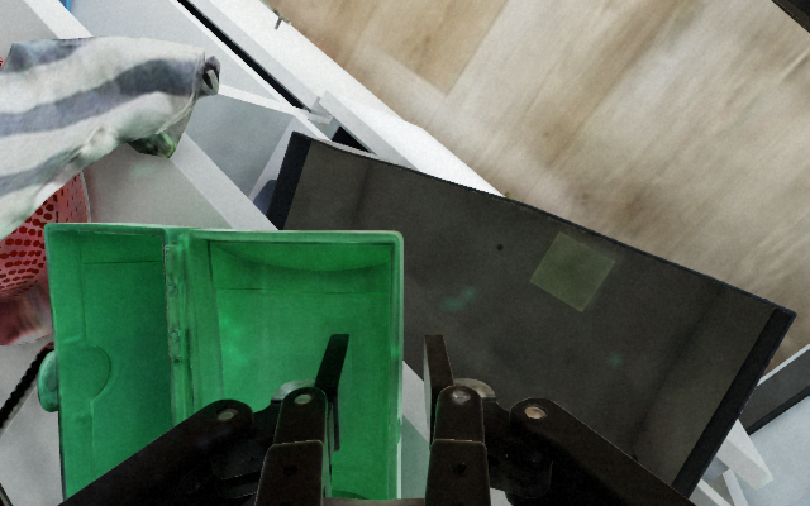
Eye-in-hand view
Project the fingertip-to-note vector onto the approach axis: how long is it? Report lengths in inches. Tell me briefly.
Something like 6.9 inches.
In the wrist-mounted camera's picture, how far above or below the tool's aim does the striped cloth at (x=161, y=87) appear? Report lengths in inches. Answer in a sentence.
I'd say 4.0 inches up.
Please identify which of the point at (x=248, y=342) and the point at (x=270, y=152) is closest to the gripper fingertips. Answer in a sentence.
It's the point at (x=248, y=342) that's closer.
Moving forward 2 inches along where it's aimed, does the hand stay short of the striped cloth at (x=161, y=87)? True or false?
True
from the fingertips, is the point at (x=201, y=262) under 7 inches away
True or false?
True
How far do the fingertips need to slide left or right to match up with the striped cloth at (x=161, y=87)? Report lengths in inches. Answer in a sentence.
It's 4.8 inches to the left.
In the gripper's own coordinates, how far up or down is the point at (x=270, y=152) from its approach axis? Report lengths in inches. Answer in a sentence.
Shift 2.3 inches up.
